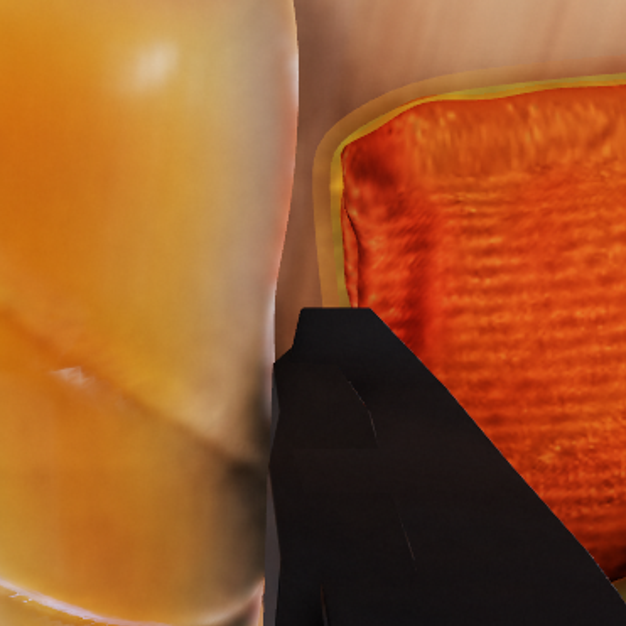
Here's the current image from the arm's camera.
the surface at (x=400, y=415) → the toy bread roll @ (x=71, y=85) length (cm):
3.0
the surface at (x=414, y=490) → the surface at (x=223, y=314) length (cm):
1.4
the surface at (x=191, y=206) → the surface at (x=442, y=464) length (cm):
2.0
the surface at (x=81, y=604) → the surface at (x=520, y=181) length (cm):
5.0
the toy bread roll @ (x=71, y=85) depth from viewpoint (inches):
2.2
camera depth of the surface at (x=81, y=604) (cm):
7.3
